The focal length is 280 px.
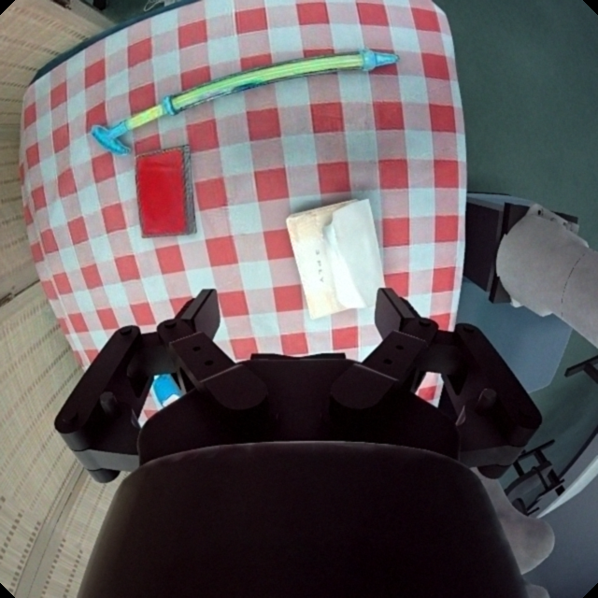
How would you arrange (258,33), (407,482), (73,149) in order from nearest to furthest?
(407,482), (258,33), (73,149)

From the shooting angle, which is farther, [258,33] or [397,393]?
[258,33]

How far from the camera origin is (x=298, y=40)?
0.841 feet

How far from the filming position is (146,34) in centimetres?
23.2

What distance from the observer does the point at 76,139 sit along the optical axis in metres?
0.290

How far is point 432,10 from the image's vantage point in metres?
0.221

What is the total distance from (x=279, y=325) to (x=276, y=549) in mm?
412

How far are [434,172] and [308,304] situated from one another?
252mm

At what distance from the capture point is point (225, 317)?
1.379 ft

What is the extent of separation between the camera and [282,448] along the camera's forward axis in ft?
0.095

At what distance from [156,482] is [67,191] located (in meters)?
0.498

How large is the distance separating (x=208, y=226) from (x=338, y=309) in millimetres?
207

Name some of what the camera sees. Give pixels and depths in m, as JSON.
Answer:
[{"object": "tissue packet", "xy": [325, 298], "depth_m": 0.363}]

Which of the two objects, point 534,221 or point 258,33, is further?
point 534,221

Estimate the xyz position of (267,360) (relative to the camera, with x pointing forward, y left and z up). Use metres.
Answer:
(0.087, 0.010, -0.019)

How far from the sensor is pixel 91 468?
0.056 m

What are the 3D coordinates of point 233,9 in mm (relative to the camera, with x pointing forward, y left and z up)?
(229, 88, 384)

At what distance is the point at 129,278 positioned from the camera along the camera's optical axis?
0.390 metres
